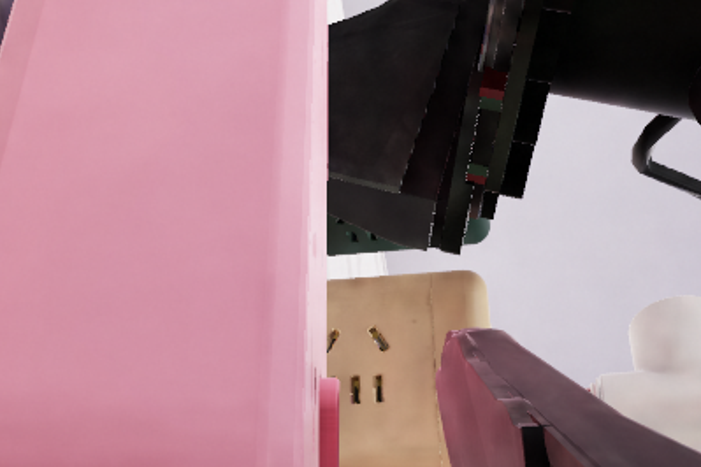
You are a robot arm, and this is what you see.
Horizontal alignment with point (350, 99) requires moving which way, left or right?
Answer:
right
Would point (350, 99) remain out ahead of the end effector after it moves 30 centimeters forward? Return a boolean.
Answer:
false
